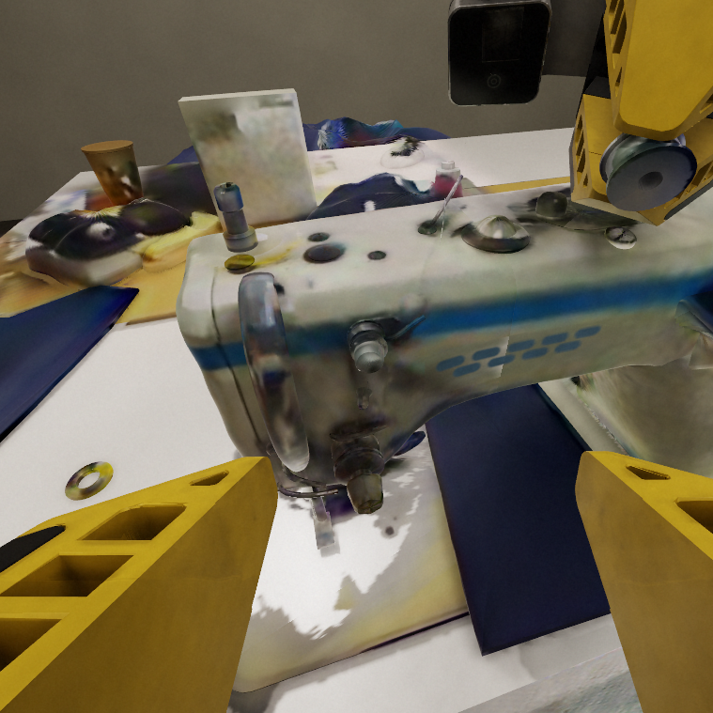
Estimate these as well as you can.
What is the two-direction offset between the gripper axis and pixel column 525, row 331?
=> Move the gripper 5.4 centimetres right and 2.3 centimetres down.
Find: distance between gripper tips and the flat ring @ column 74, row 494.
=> 40.6 centimetres in a straight line.
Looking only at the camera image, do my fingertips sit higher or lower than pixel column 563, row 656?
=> In the camera image, the fingertips appear higher than pixel column 563, row 656.
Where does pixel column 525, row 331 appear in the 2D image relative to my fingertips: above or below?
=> Pixel column 525, row 331 appears above the fingertips in the 2D image.
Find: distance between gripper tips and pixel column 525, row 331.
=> 12.8 centimetres in a straight line.
